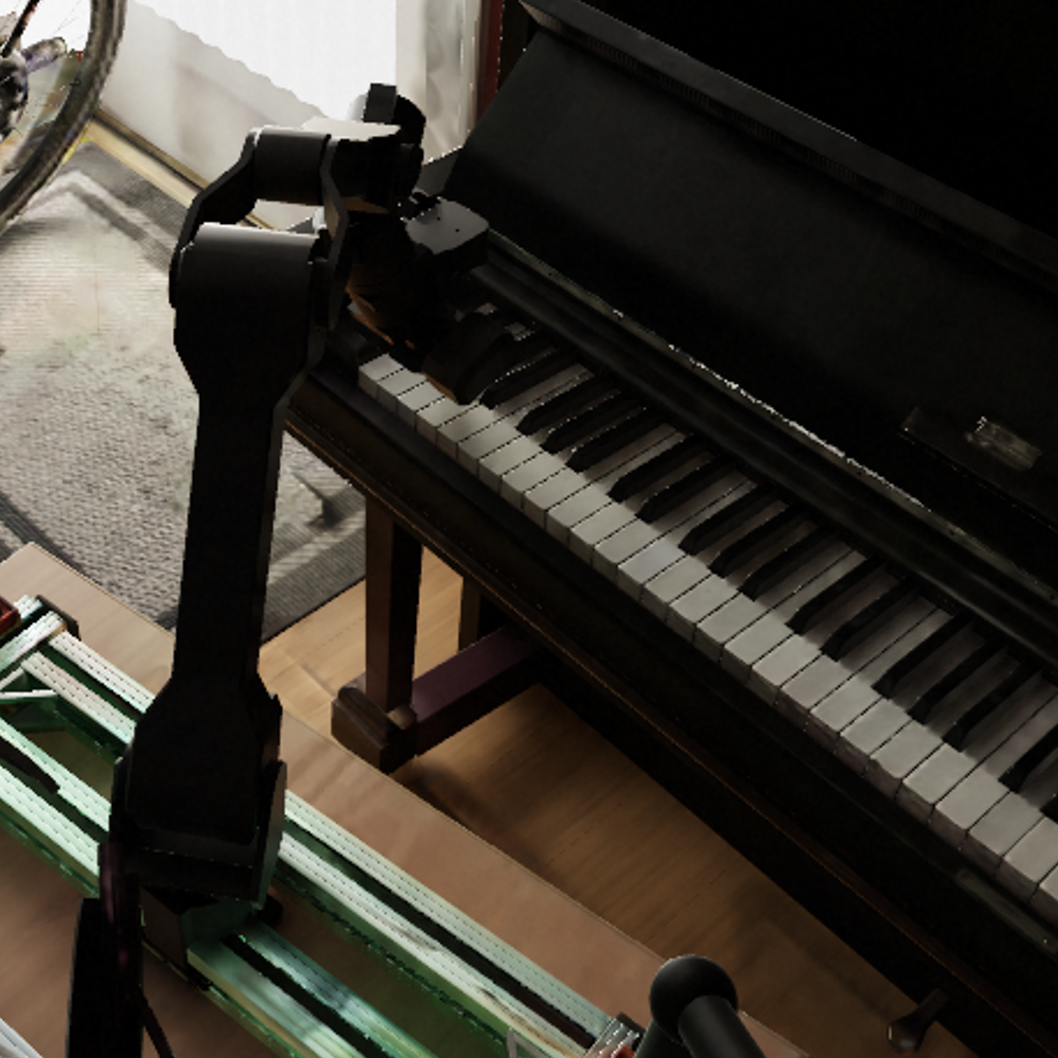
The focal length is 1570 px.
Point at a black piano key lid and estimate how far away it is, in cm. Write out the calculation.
Position in the image: (980, 359)
Edge pixels: (838, 456), (995, 210)
Apparent size = √((995 − 838)² + (456 − 210)²) = 292 px
Physical size ≈ 19.7 cm
Distance from the camera = focal length × physical size ÷ apparent size = 1570 × 19.7 ÷ 292 = 105.9 cm
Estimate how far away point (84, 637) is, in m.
1.06
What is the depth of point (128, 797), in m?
0.81
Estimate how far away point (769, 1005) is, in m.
1.66
